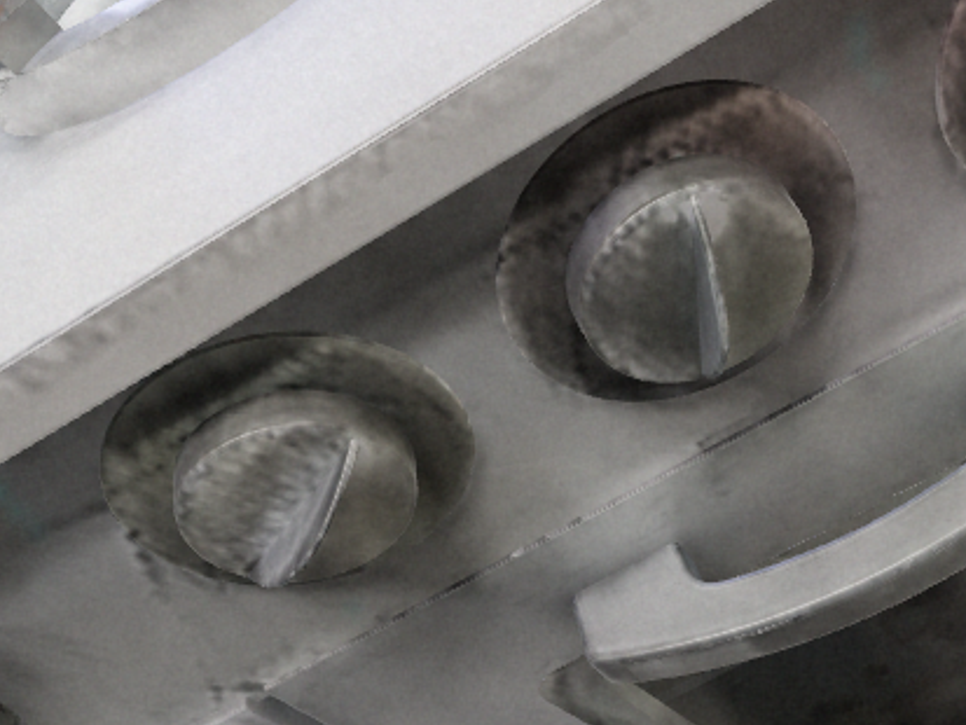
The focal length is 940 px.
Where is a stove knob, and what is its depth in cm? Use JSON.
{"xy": [272, 506], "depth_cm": 15.1}
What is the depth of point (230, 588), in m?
0.175
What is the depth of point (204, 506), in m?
0.147
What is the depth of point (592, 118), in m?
0.131
